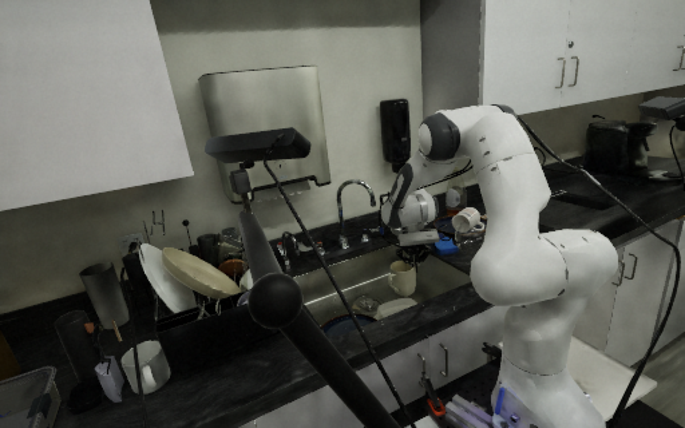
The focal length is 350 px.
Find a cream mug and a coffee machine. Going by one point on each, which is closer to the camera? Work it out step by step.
Cream mug: at (408, 281), depth ≈ 127.4 cm
Coffee machine: at (616, 145), depth ≈ 183.1 cm
Comparison: 127.4 < 183.1
Closer: cream mug
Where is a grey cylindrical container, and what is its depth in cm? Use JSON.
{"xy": [96, 280], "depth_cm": 99.9}
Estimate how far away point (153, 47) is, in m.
0.746
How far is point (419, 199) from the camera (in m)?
1.091
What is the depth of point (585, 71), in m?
1.383
